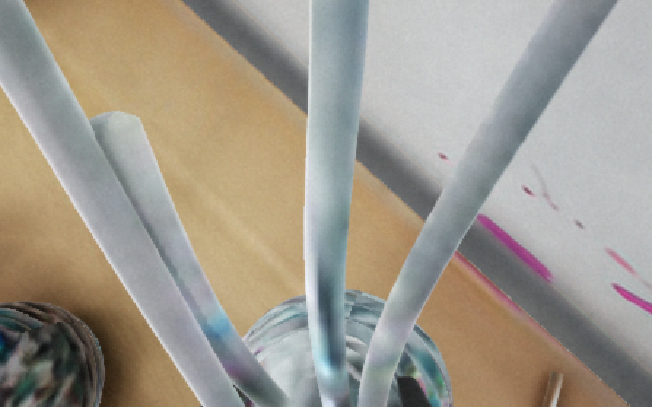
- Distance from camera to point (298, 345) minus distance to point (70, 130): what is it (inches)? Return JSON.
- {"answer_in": 3}
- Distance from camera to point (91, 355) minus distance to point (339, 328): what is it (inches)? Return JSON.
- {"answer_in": 8}
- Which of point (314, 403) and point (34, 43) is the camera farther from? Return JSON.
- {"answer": "point (314, 403)"}
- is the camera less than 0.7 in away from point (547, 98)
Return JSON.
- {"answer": false}
